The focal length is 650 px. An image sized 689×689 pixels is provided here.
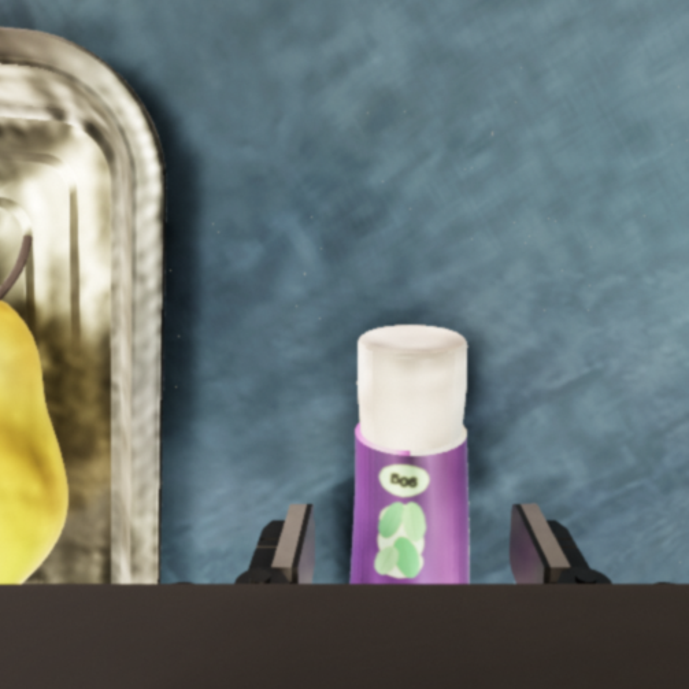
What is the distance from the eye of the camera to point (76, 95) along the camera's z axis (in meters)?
0.189

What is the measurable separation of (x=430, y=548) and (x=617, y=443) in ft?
0.247

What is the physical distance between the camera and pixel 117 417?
0.722 feet

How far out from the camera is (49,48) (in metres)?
0.180

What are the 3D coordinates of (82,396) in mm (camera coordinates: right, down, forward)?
(-86, 17, 219)

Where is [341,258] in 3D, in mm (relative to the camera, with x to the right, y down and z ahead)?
(-1, -27, 207)

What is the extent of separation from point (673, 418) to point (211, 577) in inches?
6.67

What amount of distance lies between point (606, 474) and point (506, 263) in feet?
0.267

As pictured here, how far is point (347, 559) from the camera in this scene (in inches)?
9.07

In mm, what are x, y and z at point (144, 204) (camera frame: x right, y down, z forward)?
(-56, -39, 188)

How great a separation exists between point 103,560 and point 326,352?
0.109 meters

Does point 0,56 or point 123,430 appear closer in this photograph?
point 0,56

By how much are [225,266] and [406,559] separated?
4.21 inches

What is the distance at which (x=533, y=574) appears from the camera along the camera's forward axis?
0.553 feet

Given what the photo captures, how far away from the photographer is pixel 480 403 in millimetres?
216

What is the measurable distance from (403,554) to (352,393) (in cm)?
5.4

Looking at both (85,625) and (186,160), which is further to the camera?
(186,160)

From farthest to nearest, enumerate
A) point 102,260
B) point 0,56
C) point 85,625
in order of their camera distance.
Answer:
point 102,260
point 0,56
point 85,625

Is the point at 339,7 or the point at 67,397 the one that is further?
the point at 67,397

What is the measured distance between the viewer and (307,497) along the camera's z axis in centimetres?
22.6

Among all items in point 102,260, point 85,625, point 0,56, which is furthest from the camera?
point 102,260

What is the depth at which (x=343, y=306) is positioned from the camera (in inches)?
8.28

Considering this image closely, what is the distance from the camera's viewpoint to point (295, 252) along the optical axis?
0.680 feet
